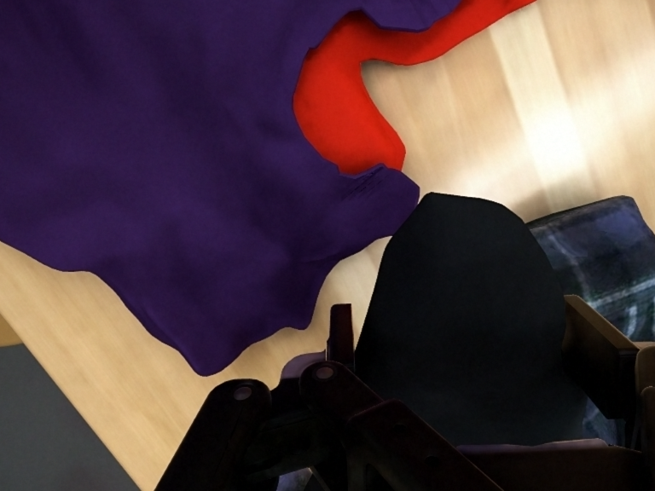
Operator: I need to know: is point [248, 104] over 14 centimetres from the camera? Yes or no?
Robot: Yes.
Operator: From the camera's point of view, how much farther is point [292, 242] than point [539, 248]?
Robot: 10.5 centimetres.
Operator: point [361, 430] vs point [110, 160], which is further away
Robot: Point [110, 160].
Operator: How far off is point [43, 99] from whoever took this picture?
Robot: 21.2 centimetres.
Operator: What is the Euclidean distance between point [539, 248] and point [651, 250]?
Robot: 12.7 centimetres.
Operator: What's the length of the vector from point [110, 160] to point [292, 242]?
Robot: 8.7 centimetres.
